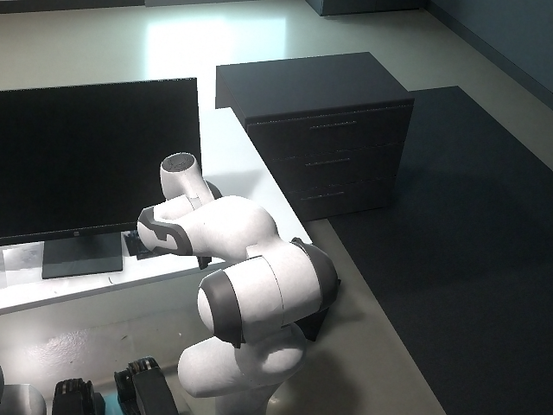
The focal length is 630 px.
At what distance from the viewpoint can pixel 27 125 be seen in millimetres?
1565

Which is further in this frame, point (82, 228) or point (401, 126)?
point (401, 126)

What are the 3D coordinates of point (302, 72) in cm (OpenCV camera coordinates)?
(12.8, -65.6, 303.5)

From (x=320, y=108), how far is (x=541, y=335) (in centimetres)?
139.1

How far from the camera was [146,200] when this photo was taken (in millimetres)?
1740

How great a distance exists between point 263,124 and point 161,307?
0.905 metres

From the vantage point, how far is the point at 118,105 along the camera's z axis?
5.255 feet

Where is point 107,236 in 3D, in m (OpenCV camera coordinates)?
(-0.524, 0.090, 1.941)

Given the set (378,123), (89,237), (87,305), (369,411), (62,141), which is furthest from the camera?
(378,123)

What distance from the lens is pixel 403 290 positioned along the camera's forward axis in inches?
113.94

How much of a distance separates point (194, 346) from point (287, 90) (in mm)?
1882

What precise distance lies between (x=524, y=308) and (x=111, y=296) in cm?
186.3

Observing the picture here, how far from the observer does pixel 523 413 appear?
7.967 feet

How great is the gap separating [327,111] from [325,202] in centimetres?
52.5

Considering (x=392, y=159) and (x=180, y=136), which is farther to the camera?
(x=392, y=159)

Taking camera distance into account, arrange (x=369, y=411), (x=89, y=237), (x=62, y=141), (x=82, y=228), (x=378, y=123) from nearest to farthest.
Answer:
1. (x=62, y=141)
2. (x=82, y=228)
3. (x=89, y=237)
4. (x=369, y=411)
5. (x=378, y=123)

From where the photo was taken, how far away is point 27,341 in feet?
8.292

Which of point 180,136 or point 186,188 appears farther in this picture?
point 180,136

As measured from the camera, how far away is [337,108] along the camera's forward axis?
2802 mm

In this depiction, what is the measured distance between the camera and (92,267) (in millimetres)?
1835

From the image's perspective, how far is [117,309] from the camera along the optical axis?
8.813ft

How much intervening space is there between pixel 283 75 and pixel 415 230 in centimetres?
103.9

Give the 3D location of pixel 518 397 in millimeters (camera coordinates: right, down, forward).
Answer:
(959, 753, 2485)
